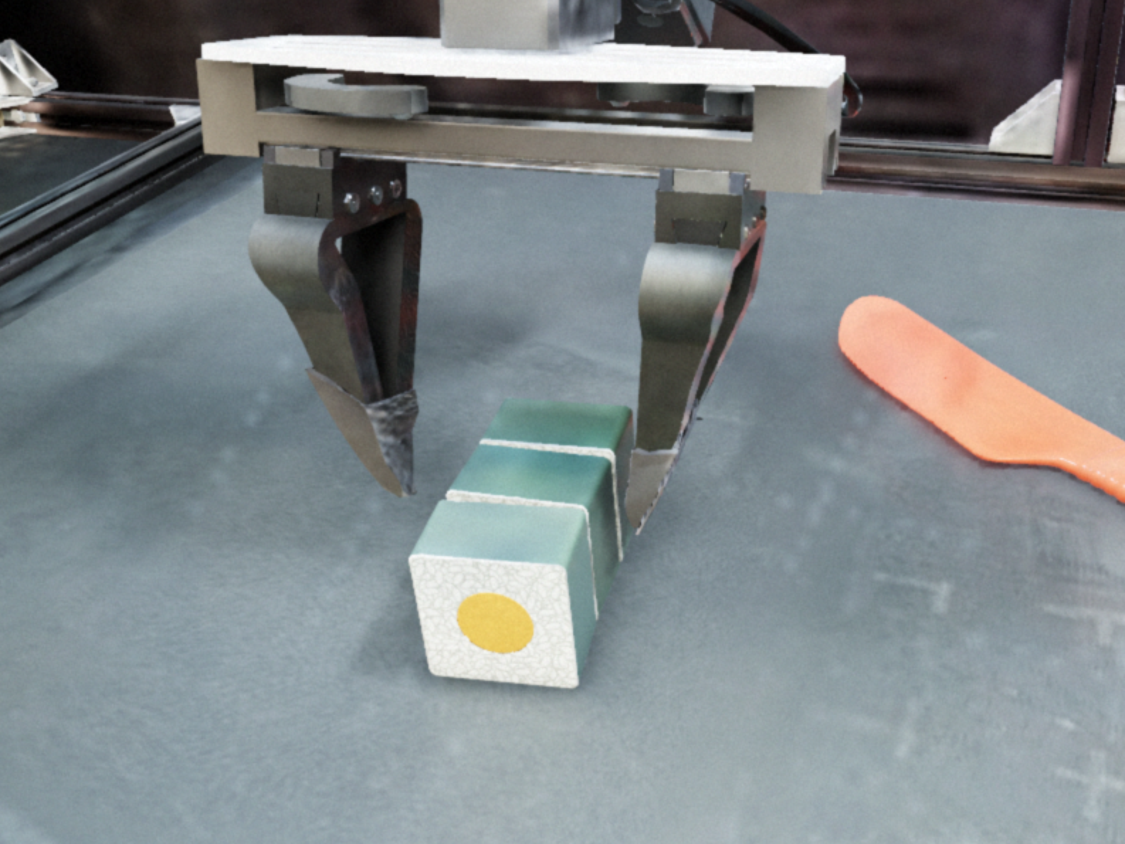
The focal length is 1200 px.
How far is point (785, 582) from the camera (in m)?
0.312
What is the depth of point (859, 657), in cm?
28.7
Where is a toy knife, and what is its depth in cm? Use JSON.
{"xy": [914, 372], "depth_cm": 39.4}
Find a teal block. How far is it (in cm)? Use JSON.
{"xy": [522, 623], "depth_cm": 27.5}
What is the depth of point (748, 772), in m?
0.259
